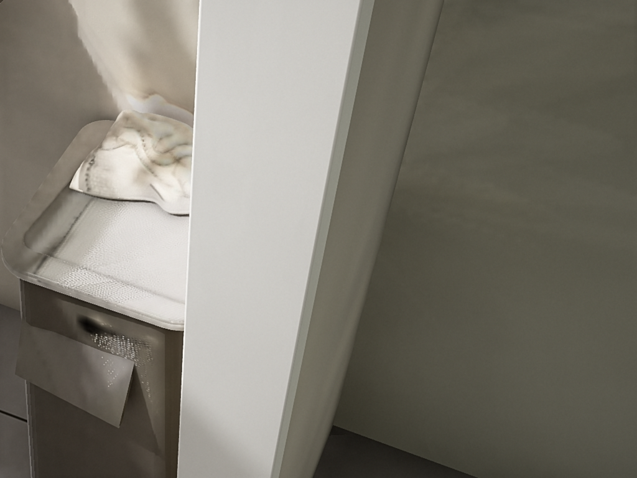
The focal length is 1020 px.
Input: Distance of the spot at pixel (x=473, y=363) relative to the crumpled cream cloth at pixel (x=126, y=157)?
Output: around 0.70 metres
Input: Distance of the spot at pixel (x=463, y=134) relative to the spot at pixel (x=4, y=20)?
Output: around 0.73 metres
Input: Distance of the spot at pixel (x=352, y=296) relative to the spot at pixel (x=135, y=68)?
Output: around 0.49 metres
Input: Distance of the spot at pixel (x=563, y=379) relative to the spot at pixel (x=341, y=18)?
Output: around 1.24 metres
Input: What distance is the spot at pixel (x=463, y=134) from the camera at?
Output: around 1.44 metres
Input: Work out which of the spot at pixel (x=473, y=363) and the crumpled cream cloth at pixel (x=126, y=157) is closer to the camera.
Output: the crumpled cream cloth at pixel (x=126, y=157)
Input: Taking 0.7 metres as the threshold, is the spot at pixel (x=563, y=379) beyond it from the camera? (Y/N)
Output: Y
Input: Work out which of the spot at pixel (x=341, y=18) and the spot at pixel (x=4, y=20) is closer to the camera.
Output: the spot at pixel (x=341, y=18)
